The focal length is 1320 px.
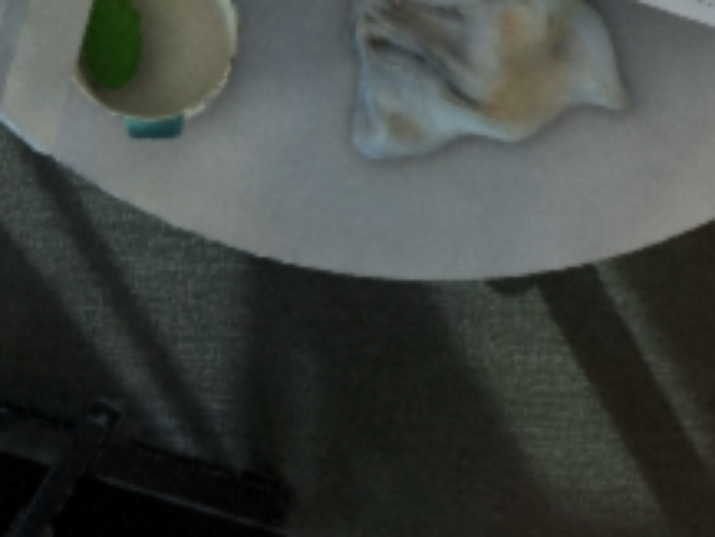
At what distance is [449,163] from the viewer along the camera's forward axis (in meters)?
1.007

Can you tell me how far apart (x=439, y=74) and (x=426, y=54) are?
1.7cm

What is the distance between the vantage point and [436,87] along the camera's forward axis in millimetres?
940

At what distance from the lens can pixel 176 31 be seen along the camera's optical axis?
988 millimetres

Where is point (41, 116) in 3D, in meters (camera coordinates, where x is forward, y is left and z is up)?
(0.738, 0.176, 0.084)

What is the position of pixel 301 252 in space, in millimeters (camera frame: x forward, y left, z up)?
(994, 43, 12)

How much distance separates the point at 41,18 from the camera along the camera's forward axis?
0.666 m

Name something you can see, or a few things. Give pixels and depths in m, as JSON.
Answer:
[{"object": "green toy vegetable", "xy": [113, 18], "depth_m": 0.954}]

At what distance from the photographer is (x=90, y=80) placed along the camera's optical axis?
980mm

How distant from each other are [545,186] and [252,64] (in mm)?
238

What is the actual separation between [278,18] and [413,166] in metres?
0.149

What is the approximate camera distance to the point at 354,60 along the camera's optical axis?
1.003 m

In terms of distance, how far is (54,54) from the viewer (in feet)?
2.387

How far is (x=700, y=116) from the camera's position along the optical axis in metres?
1.026

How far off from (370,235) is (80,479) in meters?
0.284
